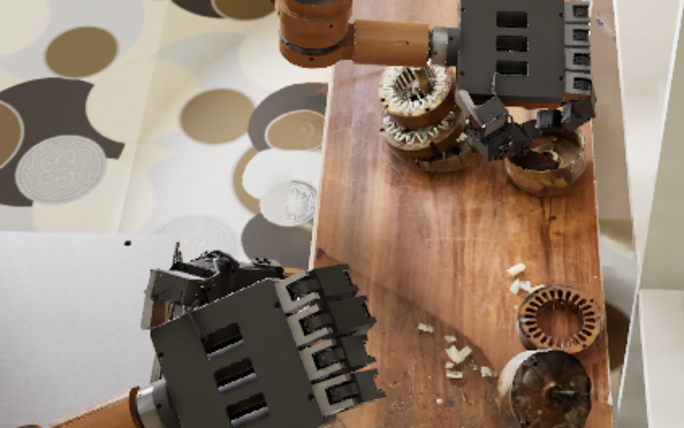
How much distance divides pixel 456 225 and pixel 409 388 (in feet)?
0.76

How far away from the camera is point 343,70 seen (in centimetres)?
186.1

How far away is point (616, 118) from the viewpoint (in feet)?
6.83

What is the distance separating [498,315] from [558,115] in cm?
25.9

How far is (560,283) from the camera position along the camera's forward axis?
1625mm

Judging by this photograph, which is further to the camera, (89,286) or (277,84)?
(277,84)

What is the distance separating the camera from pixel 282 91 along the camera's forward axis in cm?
248.4

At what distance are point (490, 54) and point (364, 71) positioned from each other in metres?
0.30

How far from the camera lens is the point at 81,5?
8.721 feet

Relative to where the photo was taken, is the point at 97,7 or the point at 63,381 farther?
the point at 97,7

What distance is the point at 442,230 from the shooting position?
168.3cm

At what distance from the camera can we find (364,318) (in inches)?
46.75

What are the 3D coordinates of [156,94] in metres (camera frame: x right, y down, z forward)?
(-0.325, -0.209, 2.498)

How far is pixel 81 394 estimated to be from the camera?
1631mm

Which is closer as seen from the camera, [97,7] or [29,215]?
[29,215]

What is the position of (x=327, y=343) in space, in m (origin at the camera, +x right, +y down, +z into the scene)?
(-0.012, 0.102, 1.137)

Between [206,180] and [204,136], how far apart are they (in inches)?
3.88
